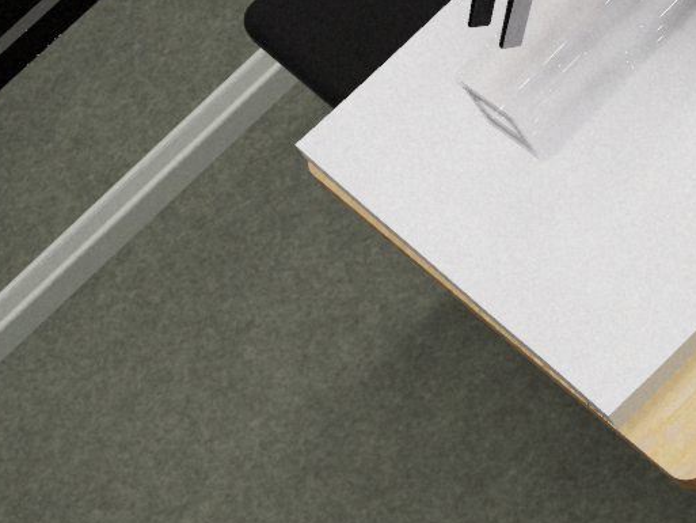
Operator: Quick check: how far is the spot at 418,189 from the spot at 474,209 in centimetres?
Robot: 7
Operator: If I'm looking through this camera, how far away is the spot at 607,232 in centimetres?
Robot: 297
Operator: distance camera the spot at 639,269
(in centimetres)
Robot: 293
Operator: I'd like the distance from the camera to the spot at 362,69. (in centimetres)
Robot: 347
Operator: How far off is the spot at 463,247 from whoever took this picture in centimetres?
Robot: 303
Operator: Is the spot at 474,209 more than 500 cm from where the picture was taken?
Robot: Nope
